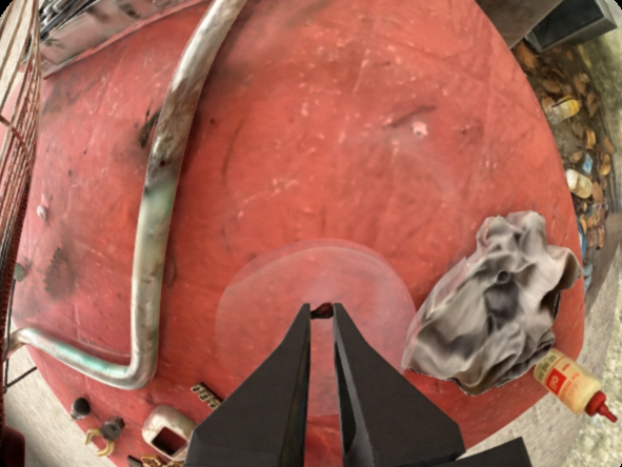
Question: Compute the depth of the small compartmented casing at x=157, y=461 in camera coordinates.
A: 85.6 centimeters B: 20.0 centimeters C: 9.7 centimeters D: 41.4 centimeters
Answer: B: 20.0 centimeters

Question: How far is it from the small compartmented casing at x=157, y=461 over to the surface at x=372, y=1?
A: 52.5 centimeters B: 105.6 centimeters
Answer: A: 52.5 centimeters

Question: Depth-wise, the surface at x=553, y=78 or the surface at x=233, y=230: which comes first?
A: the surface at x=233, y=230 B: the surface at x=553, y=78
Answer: A: the surface at x=233, y=230

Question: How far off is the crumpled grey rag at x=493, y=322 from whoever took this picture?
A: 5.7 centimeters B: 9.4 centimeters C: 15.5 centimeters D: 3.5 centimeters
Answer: C: 15.5 centimeters

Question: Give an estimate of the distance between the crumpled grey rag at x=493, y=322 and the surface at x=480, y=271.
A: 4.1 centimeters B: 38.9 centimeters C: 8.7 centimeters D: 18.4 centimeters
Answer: A: 4.1 centimeters

